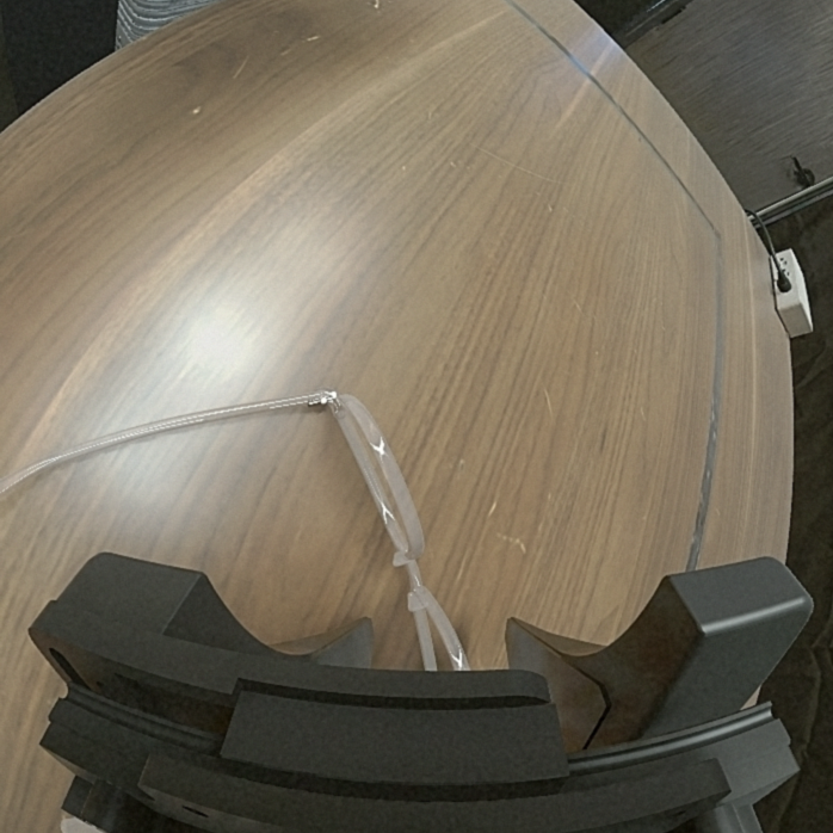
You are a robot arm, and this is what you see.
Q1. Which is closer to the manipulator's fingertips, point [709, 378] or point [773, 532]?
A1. point [709, 378]

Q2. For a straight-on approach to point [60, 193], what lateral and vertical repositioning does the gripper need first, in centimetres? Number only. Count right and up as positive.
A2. -14.3, 15.9

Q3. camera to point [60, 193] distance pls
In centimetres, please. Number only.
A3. 11.1

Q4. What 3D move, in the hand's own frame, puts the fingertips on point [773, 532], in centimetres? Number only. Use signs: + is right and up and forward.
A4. 36.7, -16.6, 19.8

